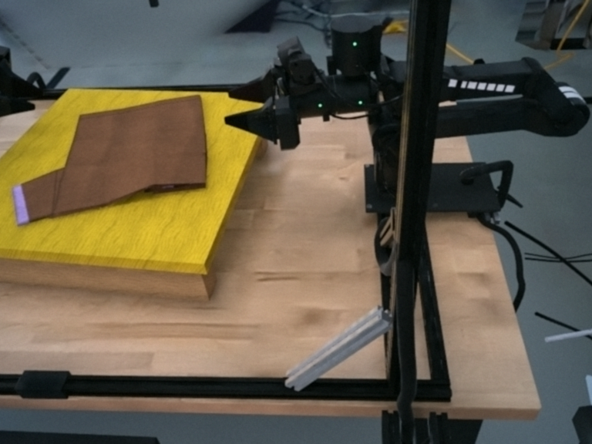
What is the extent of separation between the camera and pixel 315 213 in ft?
2.881

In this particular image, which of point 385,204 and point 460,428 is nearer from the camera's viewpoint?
point 460,428

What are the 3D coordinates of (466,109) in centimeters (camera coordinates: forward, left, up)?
(72.9, -24.2, 15.9)

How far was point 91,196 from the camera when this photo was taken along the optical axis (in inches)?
30.49

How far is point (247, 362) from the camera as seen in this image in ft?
2.219

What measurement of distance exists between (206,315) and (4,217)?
328 mm

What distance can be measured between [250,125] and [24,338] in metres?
0.431

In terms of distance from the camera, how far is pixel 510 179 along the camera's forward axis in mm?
877

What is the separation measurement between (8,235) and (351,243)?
1.620 feet

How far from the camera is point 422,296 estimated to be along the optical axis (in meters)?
0.706

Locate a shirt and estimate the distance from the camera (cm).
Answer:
(153, 159), 79.8 cm

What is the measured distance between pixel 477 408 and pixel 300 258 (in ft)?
1.083

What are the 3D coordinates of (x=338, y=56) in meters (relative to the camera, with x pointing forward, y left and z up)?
(0.688, -0.056, 0.219)

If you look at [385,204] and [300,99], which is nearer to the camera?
[300,99]

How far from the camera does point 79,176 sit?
0.813m

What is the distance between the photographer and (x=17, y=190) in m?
0.809

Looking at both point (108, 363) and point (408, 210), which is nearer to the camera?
point (408, 210)

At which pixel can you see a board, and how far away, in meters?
[179,224], 0.727 meters

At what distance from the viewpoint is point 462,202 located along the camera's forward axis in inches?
32.66
